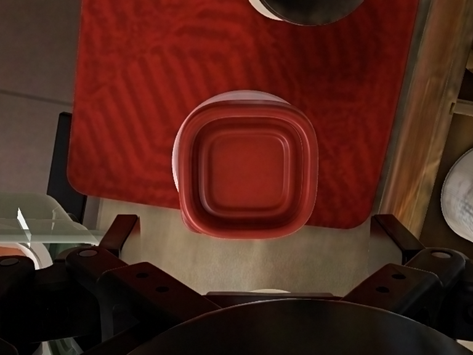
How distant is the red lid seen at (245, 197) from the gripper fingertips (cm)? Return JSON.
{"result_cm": 7.4}
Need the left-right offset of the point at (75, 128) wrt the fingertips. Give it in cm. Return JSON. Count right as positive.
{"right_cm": -9.8}
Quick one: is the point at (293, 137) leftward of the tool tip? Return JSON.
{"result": false}
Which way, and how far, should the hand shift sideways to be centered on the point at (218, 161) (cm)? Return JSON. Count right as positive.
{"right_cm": -1.3}
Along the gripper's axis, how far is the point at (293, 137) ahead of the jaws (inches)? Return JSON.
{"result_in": 2.9}
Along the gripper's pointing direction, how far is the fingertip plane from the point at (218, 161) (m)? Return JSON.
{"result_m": 0.074}
